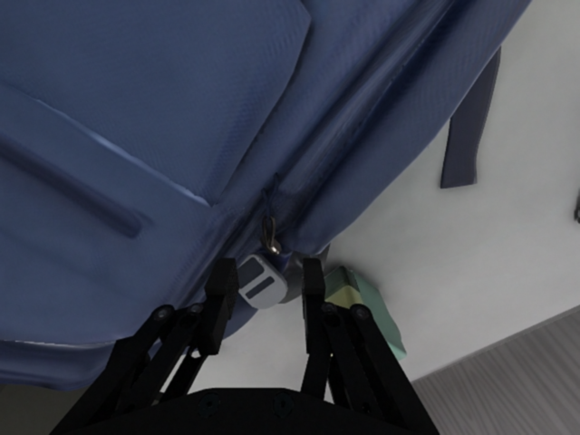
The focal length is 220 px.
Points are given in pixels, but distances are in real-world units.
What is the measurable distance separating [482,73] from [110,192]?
0.792 feet

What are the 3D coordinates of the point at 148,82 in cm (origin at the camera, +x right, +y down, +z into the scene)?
(-5.7, -5.5, 8.9)

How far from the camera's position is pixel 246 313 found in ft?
0.522

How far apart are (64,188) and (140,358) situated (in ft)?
0.347

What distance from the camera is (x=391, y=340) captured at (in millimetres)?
187

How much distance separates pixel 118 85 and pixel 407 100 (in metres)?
0.122

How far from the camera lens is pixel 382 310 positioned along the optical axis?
8.59 inches

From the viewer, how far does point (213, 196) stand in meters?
0.114

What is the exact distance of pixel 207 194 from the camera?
113 millimetres

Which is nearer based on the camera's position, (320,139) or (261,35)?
(261,35)

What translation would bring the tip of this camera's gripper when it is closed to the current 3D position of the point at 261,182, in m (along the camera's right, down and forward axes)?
(-0.006, -0.046, 0.015)

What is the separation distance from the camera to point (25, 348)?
140 mm

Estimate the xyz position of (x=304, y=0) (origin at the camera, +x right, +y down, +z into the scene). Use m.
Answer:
(0.005, -0.078, 0.080)

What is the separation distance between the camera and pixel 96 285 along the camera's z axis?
12.1 cm

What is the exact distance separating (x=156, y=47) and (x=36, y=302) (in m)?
0.145

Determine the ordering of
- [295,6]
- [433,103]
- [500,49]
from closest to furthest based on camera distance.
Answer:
[295,6] < [433,103] < [500,49]

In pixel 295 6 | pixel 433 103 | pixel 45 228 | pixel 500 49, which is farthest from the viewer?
pixel 500 49

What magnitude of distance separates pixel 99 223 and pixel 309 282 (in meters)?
0.115

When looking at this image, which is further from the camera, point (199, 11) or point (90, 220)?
point (90, 220)

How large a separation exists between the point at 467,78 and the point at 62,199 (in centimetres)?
19.7

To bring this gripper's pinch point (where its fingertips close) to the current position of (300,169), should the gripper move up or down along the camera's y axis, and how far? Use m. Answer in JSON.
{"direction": "up", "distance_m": 0.052}

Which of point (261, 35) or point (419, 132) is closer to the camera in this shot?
point (261, 35)

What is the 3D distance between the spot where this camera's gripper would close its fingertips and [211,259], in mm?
51

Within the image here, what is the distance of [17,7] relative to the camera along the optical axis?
8.2 centimetres

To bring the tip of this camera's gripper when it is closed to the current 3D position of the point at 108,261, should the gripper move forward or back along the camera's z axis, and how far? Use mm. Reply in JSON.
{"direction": "forward", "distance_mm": 19}

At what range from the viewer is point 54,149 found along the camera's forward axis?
0.340ft

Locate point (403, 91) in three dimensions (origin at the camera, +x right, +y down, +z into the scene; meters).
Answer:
(0.049, -0.054, 0.095)
